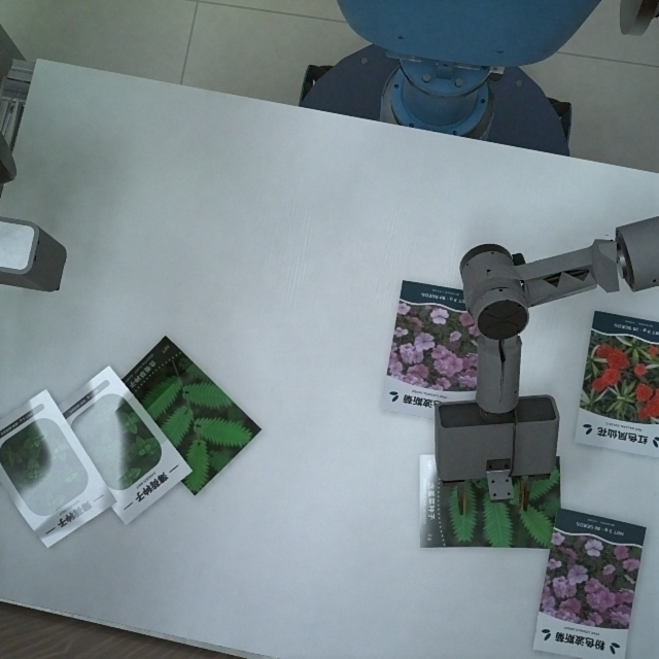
range to the pink flower seed packet at [590, 577] - 129 centimetres
camera depth of the green sprout seed packet at [71, 483] - 133 centimetres
range the pink flower seed packet at [590, 577] to the green sprout seed packet at [71, 483] - 65 centimetres
sensor-to-pixel [292, 229] distance - 139 centimetres
